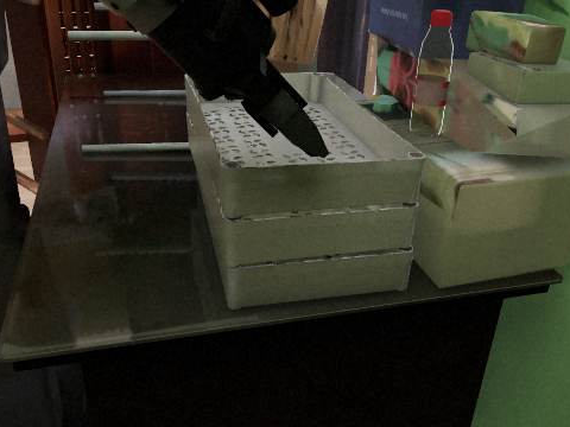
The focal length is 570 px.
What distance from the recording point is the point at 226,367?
2.151ft

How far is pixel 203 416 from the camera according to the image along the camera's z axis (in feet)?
2.233

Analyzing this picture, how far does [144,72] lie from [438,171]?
1078mm

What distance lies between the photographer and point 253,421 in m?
0.707

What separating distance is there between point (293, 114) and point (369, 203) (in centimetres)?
15.8

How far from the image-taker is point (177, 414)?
0.667 m

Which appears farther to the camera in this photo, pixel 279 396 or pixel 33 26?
pixel 33 26

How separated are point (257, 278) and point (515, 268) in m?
0.307

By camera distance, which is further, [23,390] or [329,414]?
[23,390]

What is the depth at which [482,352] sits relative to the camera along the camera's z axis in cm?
77.2

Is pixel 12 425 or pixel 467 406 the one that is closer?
pixel 467 406

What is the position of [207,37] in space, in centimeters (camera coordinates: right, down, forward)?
(-5.6, -12.8, 41.7)

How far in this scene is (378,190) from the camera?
21.93 inches

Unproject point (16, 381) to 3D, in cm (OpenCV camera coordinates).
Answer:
(-47.1, 29.5, 102.9)

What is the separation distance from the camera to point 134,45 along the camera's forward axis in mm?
1450

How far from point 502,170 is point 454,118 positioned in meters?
0.107

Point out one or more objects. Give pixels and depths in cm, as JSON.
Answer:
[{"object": "small floral box", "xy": [537, 45], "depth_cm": 58.9}, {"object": "flat box", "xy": [493, 69], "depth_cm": 62.6}, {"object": "white pole", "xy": [132, 146], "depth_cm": 95.1}, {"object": "clear water bottle", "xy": [442, 45], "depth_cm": 64.9}]

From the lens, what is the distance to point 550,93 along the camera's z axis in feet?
1.963
